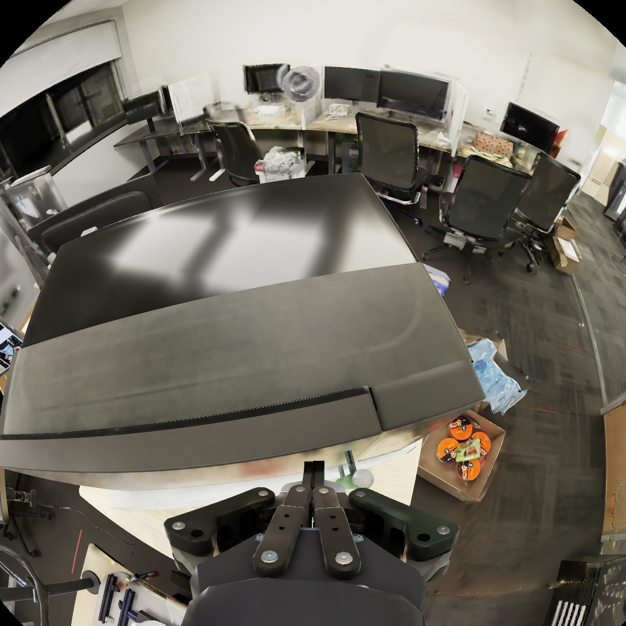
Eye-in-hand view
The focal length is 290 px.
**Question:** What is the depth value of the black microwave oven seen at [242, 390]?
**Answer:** 0.176 metres.

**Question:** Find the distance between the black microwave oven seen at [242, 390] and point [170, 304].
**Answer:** 0.101 metres.

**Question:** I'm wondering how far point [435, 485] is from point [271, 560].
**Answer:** 1.551 metres.

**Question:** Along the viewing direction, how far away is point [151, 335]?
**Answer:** 0.201 metres.

